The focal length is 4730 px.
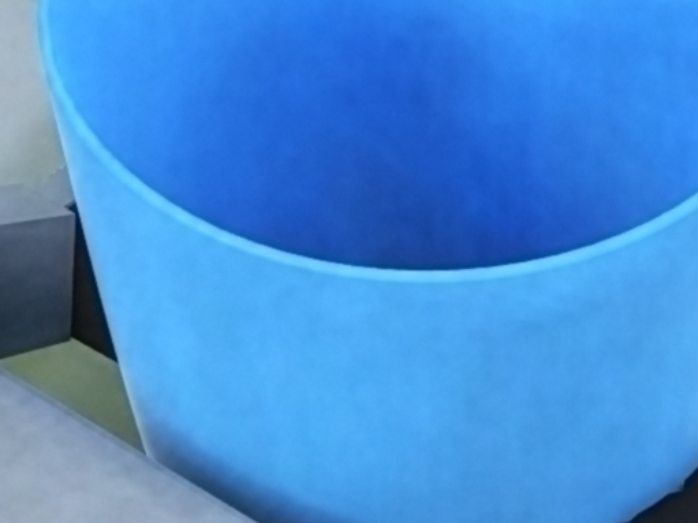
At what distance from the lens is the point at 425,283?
1.410 feet

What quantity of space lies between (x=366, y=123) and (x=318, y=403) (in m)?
0.069

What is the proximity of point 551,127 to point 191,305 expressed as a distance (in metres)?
0.075

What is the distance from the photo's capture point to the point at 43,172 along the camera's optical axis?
62.3 centimetres

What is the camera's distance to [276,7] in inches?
19.56

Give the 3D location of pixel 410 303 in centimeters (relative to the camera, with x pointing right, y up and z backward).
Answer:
(0.6, -0.4, -43.2)

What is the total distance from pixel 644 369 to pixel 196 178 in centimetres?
7.0

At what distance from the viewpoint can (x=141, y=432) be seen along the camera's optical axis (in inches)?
19.07

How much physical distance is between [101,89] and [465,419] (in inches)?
2.24

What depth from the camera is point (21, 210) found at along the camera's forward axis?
0.500 meters

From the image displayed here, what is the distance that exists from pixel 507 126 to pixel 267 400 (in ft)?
0.231

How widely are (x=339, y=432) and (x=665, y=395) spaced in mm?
33

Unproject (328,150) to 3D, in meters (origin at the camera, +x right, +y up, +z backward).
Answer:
(-0.002, 0.012, -0.511)

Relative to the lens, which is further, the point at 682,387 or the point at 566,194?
the point at 566,194

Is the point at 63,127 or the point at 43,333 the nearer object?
the point at 63,127

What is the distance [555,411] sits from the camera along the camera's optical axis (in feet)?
1.473

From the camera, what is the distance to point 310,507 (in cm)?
46.3

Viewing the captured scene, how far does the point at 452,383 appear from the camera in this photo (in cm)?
44.2

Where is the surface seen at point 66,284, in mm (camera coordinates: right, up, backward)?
(-30, -2, -507)

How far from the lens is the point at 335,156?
0.512m
